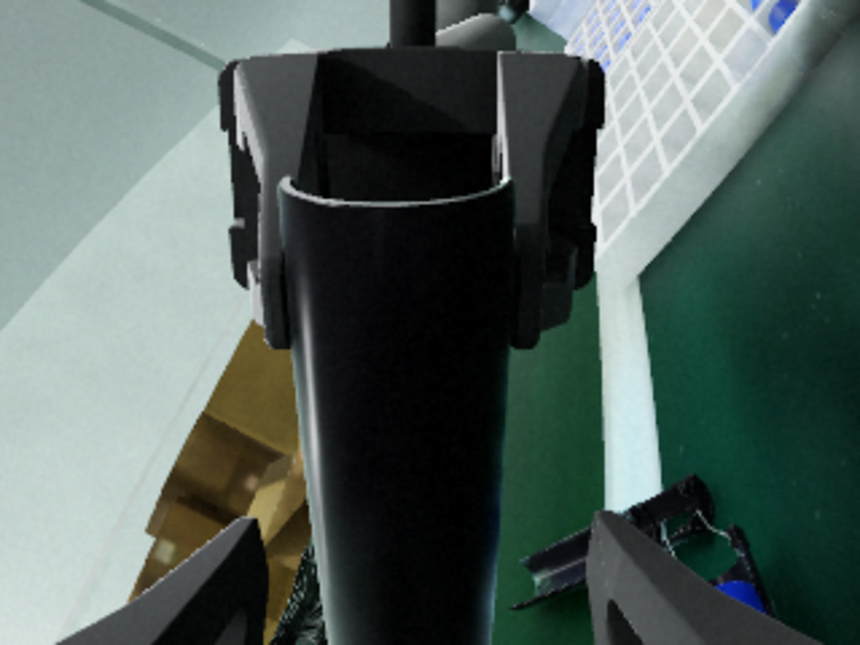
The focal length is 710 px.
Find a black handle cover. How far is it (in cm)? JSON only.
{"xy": [428, 444], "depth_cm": 10.4}
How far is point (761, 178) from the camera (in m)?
0.424
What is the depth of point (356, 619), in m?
0.121
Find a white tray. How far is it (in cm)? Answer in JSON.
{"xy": [670, 98], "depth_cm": 56.2}
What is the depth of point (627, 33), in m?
0.772
